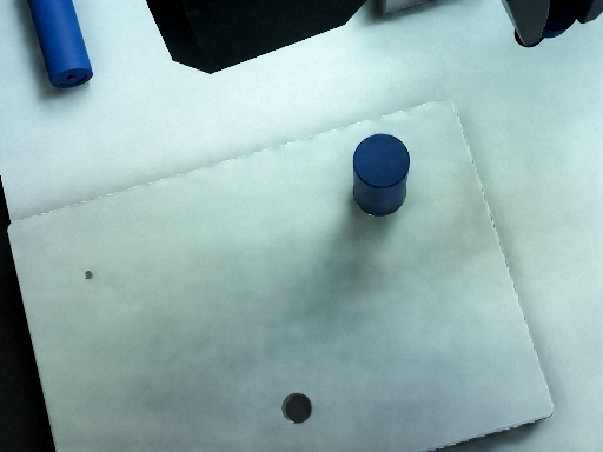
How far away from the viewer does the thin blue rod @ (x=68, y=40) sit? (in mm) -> 330 millimeters
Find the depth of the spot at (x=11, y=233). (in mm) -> 319 millimeters
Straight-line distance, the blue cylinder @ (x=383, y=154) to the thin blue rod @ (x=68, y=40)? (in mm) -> 121 millimeters
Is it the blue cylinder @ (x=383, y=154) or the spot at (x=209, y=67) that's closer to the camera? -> The spot at (x=209, y=67)
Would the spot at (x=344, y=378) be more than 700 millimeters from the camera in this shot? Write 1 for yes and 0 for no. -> 0
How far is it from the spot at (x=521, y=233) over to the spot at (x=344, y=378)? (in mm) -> 76 millimeters
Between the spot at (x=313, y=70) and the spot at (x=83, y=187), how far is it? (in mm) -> 88 millimeters
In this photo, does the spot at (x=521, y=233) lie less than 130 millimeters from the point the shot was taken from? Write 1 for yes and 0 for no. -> 0
